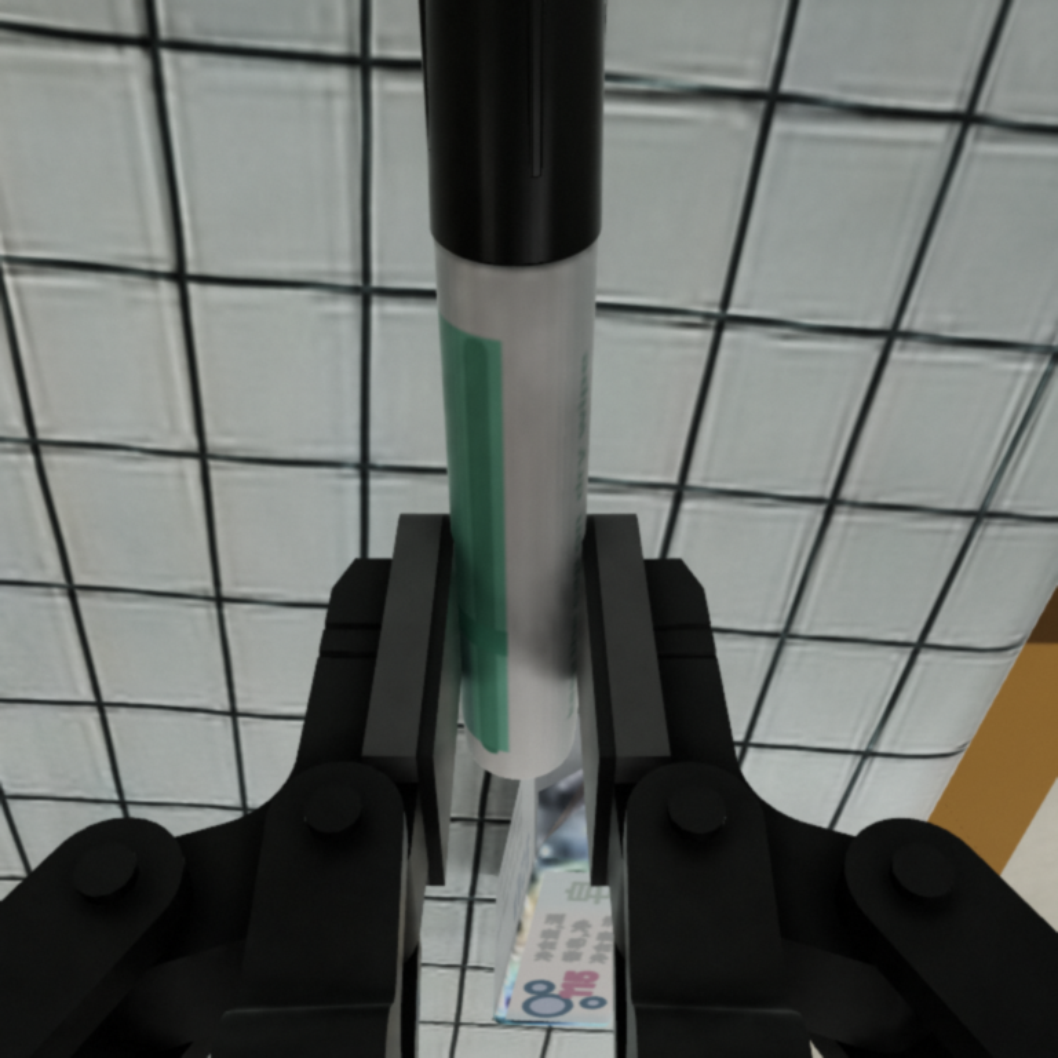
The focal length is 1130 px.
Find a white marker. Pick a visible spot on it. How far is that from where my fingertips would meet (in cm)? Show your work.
Where the fingertips would meet: at (518, 610), depth ≈ 13.3 cm
White marker: at (536, 526), depth ≈ 11.9 cm
Ahead = object depth - fingertip depth = 11.9 - 13.3 = -1.4 cm
Right of the fingertips ≈ 0.2 cm
Down from the fingertips ≈ -1.0 cm
Straight-line distance = √(ahead² + right² + down²) = √((-1.4)² + 0.2² + (-1.0)²) = 1.7 cm
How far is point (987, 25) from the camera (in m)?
0.199
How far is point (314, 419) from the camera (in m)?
0.255
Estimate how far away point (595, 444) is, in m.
0.260
